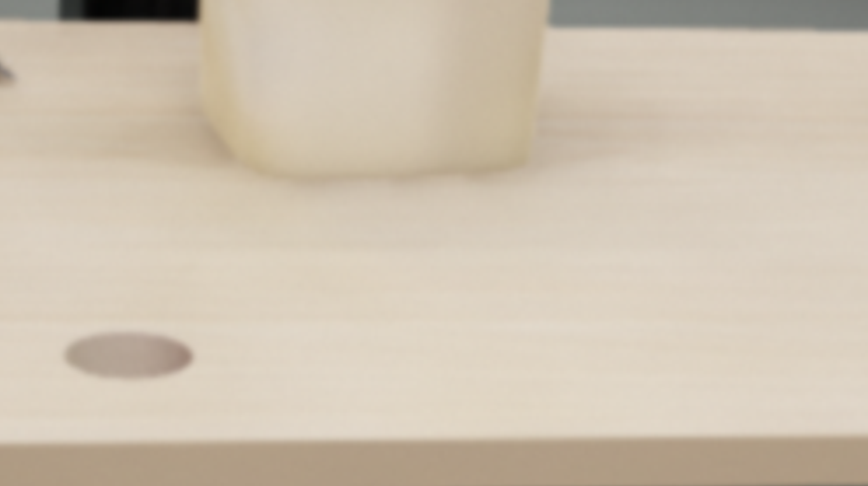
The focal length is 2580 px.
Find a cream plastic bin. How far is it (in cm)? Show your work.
Location: (470, 75)
Opposite edges: (199, 73), (541, 73)
Size in the image = 541 - 199 = 342 px
Real size: about 17.7 cm
Distance = focal length * real size / size in the image = 2580 * 17.7 / 342 = 133.5 cm
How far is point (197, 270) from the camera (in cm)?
109.8
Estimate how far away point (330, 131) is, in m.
1.214
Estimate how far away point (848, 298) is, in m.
1.104
